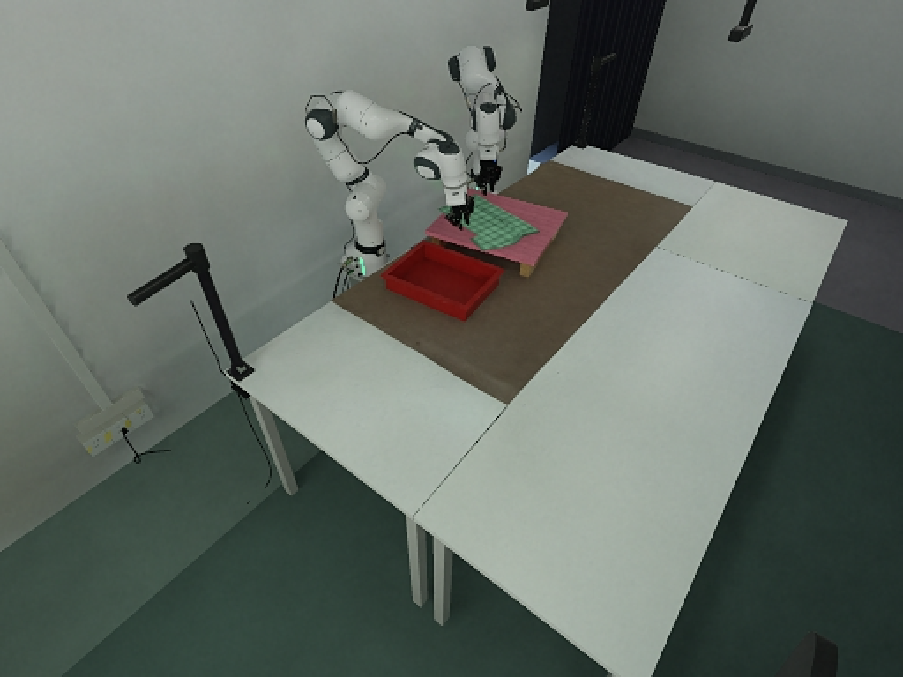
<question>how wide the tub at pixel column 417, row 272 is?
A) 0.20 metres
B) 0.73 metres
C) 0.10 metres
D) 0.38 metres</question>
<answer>D</answer>
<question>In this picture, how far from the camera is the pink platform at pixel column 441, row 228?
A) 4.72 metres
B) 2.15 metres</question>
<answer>B</answer>
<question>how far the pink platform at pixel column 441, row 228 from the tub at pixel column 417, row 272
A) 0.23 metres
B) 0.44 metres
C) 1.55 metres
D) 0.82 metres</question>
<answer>A</answer>
